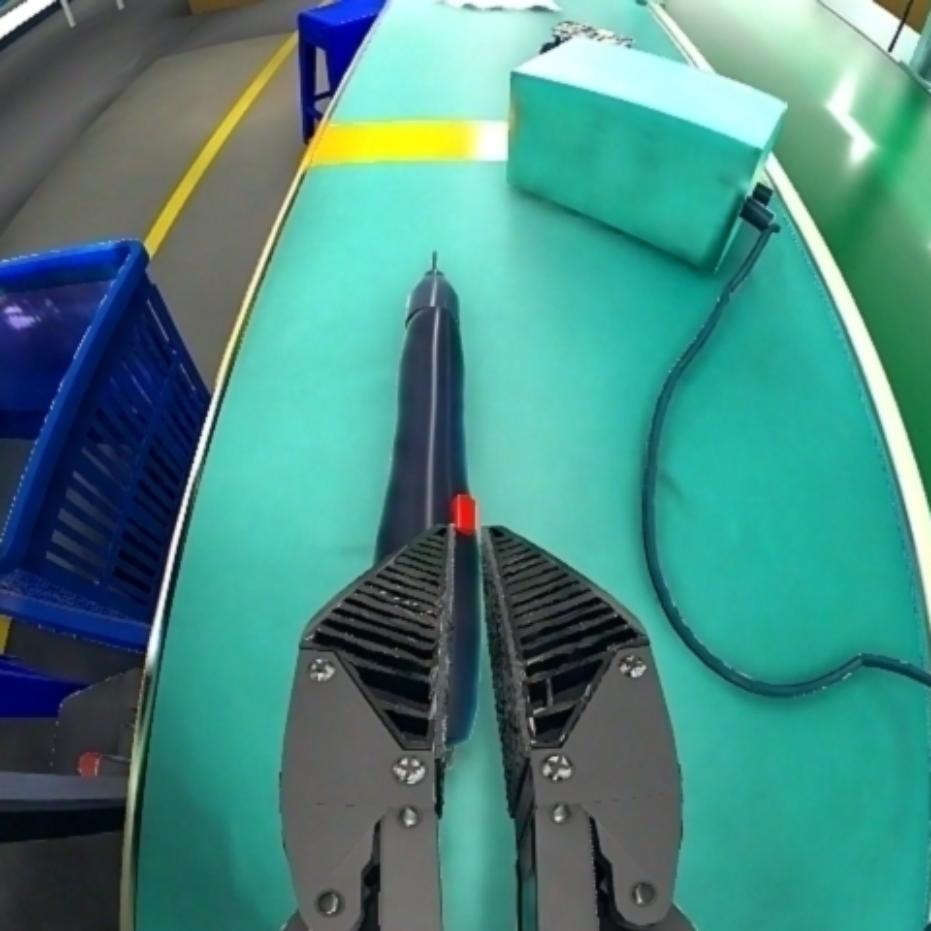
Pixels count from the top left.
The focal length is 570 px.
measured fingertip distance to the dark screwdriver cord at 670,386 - 15.8 centimetres
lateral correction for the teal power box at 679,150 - right: 12.0 centimetres
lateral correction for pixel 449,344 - left: 0.4 centimetres
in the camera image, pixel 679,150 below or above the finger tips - above
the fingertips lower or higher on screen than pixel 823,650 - higher
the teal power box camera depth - 25.5 centimetres
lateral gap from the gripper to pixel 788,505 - right: 16.0 centimetres
